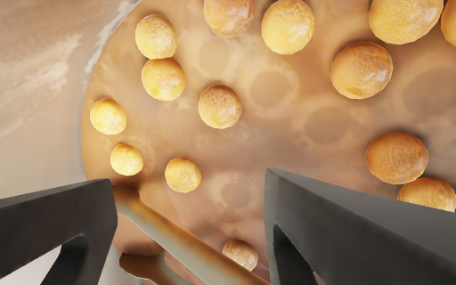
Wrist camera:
To aim directly at point (206, 248), the end effector must shift, in its own camera frame, down.
In the gripper's forward direction, the gap from the tips to the fish ball at (218, 100) measures 0.085 m.
You point straight at the fish ball at (218, 100) after moving 0.005 m to the right and 0.007 m up.
The approach-axis offset between the TCP and point (206, 248) is 0.047 m.
In the end effector's own frame, reaching point (432, 36) takes a move of 0.098 m to the right, 0.039 m up and 0.062 m forward.
The forward distance from the fingertips along the approach axis to point (123, 35) is 0.115 m.
Compared with the jaws, point (123, 35) is off to the left.
